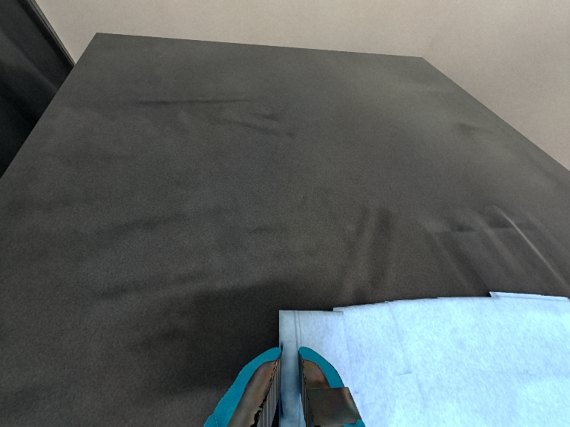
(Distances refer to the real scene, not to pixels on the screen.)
the point at <404, 273> → the point at <399, 310> length: 54 mm
the point at <525, 196> depth estimate: 392 mm
depth reading for the point at <467, 104>: 588 mm
